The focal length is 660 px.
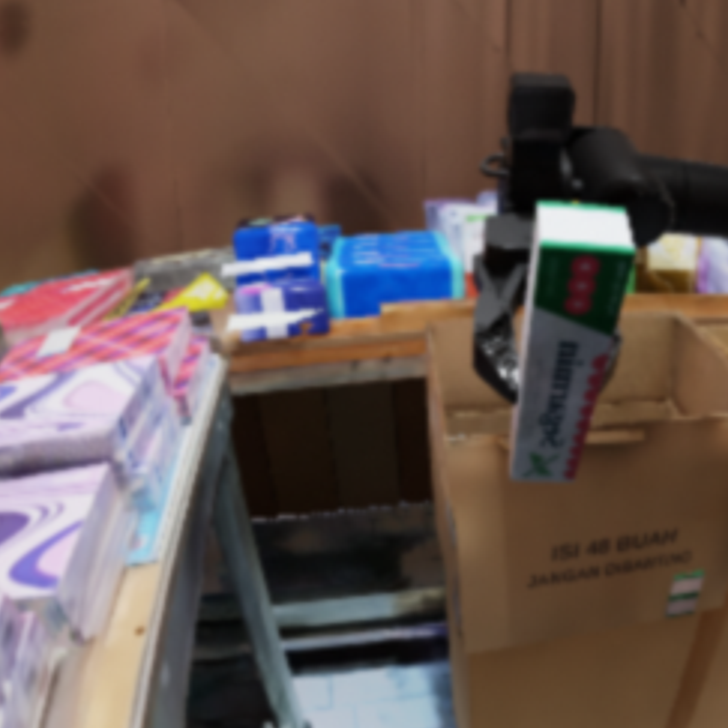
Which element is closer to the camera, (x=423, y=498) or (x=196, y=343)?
(x=196, y=343)

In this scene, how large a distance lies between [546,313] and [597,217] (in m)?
0.053

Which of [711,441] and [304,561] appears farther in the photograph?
[304,561]

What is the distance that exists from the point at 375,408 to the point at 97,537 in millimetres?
1331

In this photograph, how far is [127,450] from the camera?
563 mm

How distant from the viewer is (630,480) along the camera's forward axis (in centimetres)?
66.6

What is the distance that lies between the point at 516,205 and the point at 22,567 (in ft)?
1.497

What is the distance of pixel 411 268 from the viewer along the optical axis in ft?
3.007

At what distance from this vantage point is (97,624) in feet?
1.412

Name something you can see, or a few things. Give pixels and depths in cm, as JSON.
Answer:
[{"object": "toothpaste box", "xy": [561, 414], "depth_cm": 36.5}, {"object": "plastic-wrapped pack", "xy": [142, 471], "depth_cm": 56.2}]

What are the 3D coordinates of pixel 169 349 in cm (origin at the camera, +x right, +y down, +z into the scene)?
(-22.0, -2.1, 72.7)

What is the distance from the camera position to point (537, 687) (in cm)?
85.8

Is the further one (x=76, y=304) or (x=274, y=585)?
(x=274, y=585)

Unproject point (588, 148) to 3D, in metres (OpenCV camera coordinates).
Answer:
(0.199, -0.207, 0.568)

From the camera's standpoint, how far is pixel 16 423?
0.571 m

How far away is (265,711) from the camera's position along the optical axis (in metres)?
1.265

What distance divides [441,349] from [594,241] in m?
0.636

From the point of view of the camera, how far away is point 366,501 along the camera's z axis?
1905mm
